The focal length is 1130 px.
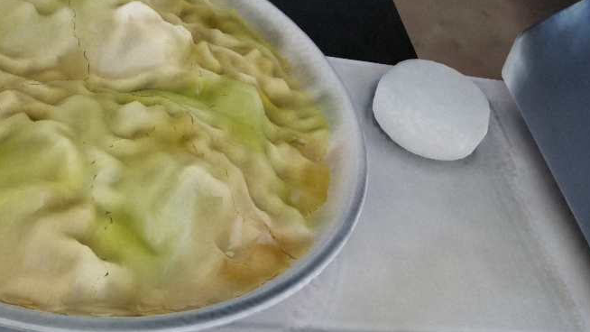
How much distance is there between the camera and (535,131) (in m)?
0.430

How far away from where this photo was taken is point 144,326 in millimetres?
278

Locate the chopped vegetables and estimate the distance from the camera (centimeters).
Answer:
(80, 120), 30.9 centimeters

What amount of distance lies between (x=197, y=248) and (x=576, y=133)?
167 millimetres

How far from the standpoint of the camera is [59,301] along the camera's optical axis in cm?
28.1

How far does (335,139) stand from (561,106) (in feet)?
0.332

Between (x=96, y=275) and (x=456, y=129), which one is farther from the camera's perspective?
(x=456, y=129)

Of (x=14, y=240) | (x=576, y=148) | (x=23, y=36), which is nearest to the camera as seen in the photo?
(x=14, y=240)

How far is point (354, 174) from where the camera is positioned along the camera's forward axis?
34.6cm

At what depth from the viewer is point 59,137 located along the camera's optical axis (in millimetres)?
299

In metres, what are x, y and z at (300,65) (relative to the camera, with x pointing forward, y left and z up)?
(0.387, -0.002, 0.035)

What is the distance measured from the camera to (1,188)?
29.0 centimetres

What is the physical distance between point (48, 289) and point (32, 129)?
45 millimetres

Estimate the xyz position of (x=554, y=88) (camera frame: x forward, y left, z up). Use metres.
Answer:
(0.421, -0.097, 0.029)

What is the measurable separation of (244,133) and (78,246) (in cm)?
7.2

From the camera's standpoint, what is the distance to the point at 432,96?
16.26 inches

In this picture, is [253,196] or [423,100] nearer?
[253,196]

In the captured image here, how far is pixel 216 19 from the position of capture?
39.4 cm
